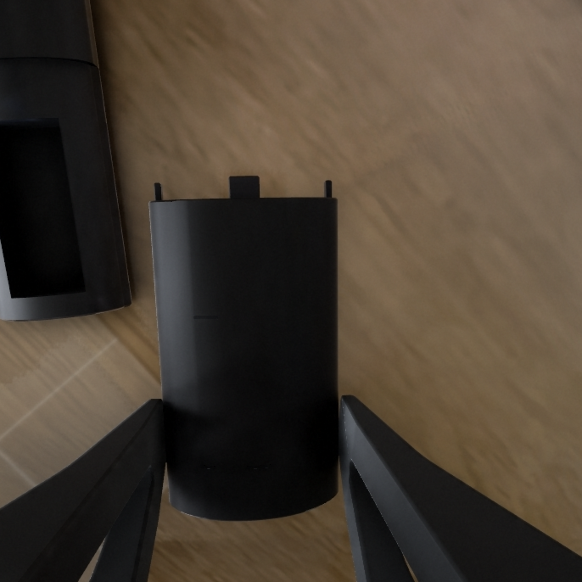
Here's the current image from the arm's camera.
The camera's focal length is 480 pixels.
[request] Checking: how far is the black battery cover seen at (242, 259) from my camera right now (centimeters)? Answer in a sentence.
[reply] The black battery cover seen at (242, 259) sits 9.5 centimeters from the camera.
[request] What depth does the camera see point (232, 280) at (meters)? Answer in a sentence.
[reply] Relative to the camera, point (232, 280) sits at a depth of 0.096 meters.
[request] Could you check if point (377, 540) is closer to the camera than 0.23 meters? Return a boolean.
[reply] true
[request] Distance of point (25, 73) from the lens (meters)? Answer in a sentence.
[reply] The camera is separated from point (25, 73) by 0.127 meters.
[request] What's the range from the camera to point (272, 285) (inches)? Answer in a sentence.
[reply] Point (272, 285) has a depth from the camera of 3.8 inches.
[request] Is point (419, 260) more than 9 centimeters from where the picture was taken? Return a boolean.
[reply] true
